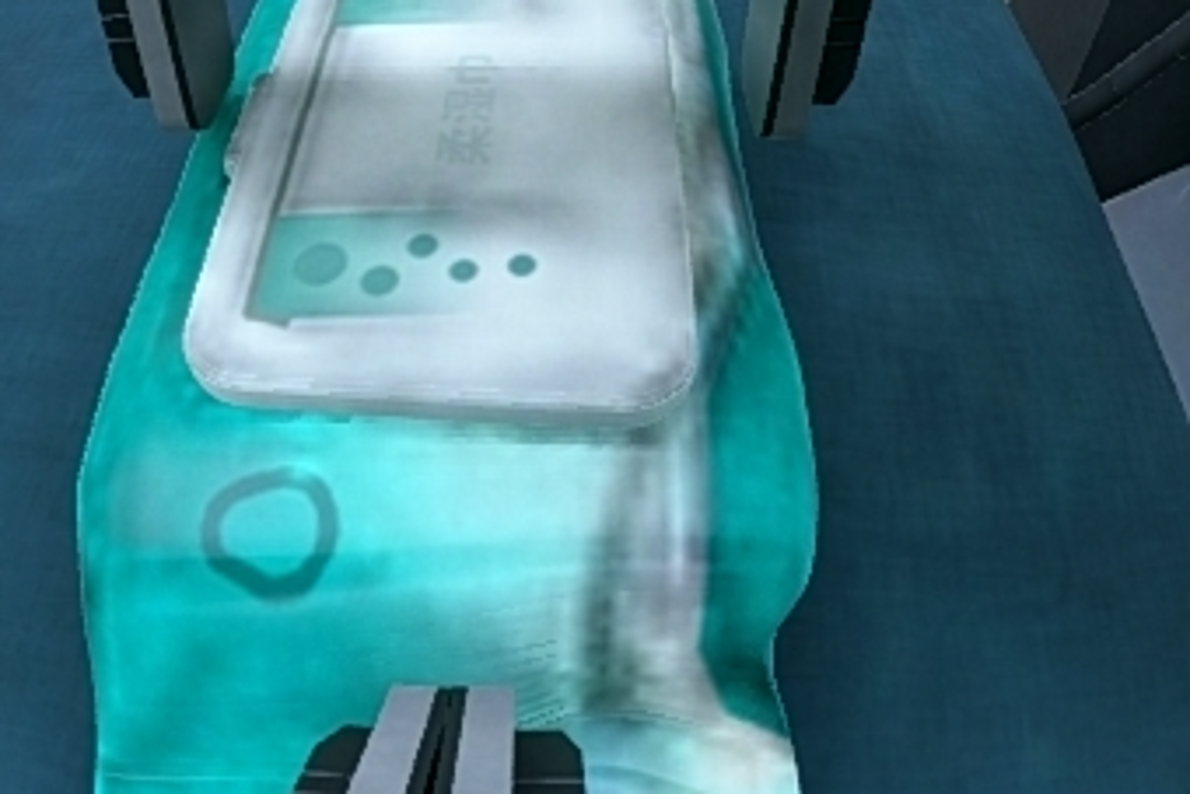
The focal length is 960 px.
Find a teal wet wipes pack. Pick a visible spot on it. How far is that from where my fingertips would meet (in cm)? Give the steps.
Where the fingertips would meet: at (452, 788), depth ≈ 9.6 cm
Teal wet wipes pack: at (512, 334), depth ≈ 11.6 cm
Forward = object depth - fingertip depth = 11.6 - 9.6 = 2.0 cm
Right of the fingertips ≈ 0.6 cm
Down from the fingertips ≈ -5.0 cm
Straight-line distance = √(forward² + right² + down²) = √(2.0² + 0.6² + (-5.0)²) = 5.4 cm
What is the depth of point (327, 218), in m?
0.128
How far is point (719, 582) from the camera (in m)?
0.108
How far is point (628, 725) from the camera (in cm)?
11.4
